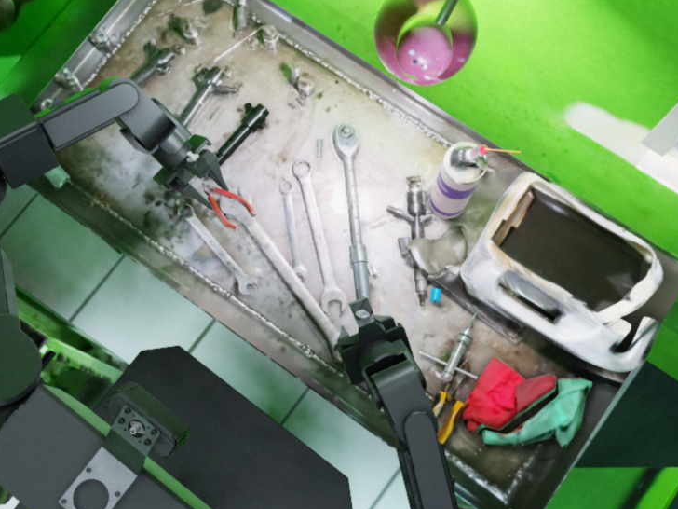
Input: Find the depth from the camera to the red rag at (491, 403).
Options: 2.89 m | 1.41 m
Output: 1.41 m
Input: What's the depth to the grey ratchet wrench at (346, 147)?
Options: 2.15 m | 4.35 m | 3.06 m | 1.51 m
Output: 1.51 m
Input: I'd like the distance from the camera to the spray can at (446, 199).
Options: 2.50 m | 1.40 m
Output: 1.40 m
